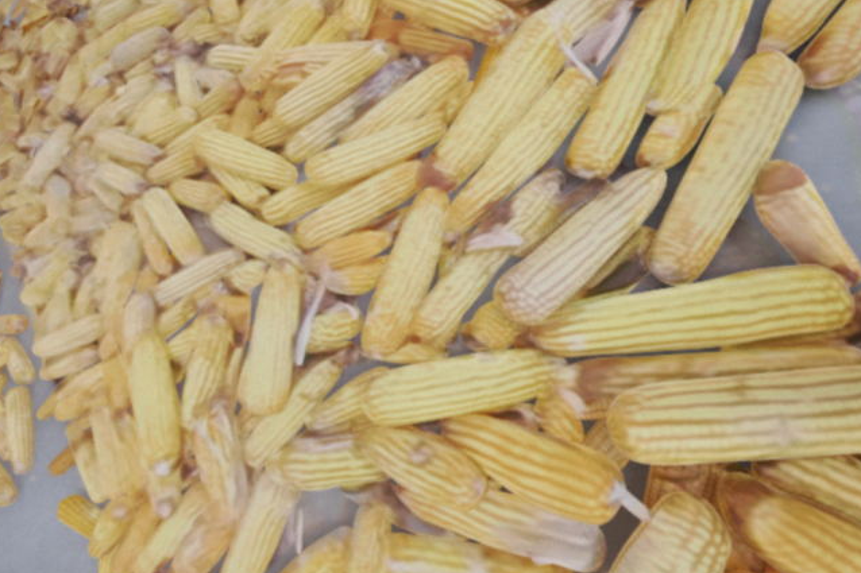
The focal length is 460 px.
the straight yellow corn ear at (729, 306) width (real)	5.0 centimeters.
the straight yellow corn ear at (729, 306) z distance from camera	34.0 centimeters.
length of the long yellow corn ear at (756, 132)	20.3 centimeters.
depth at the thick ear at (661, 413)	31.5 centimeters.
